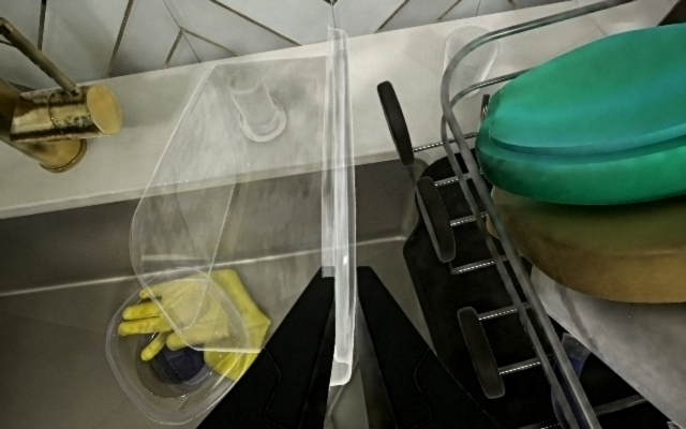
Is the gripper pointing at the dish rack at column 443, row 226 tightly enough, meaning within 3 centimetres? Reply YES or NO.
NO.
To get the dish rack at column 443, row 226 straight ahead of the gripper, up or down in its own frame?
down
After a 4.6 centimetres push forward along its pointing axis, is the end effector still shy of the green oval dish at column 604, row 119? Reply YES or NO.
YES.
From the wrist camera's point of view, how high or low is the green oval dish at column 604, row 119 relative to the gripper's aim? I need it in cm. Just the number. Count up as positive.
2.4
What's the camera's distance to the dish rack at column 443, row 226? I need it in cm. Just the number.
16.0
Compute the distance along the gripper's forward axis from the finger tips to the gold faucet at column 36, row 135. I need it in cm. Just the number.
22.3
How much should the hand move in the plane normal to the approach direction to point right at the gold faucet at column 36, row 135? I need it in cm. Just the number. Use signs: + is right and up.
-26.0, -3.7
